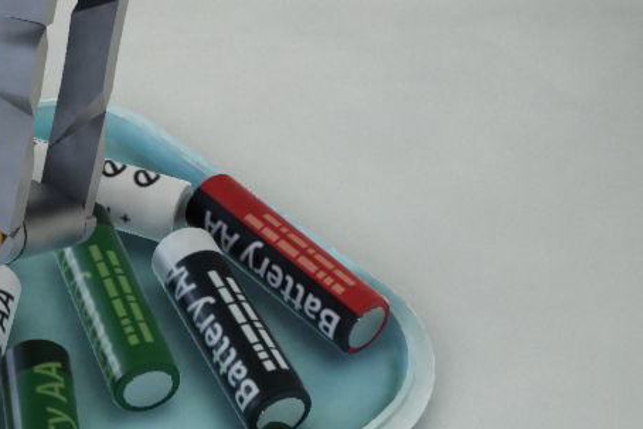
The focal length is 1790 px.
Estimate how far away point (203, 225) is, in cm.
37.9
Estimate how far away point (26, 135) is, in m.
0.277
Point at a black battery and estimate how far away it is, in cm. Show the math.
Location: (232, 315)
Edges: (199, 350), (260, 315)
Span in pixels = √((260 - 199)² + (350 - 315)²) = 70 px
Physical span ≈ 1.4 cm
Depth = focal length · physical span / span in pixels = 1790 · 1.4 / 70 = 35.8 cm
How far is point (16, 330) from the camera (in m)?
0.369
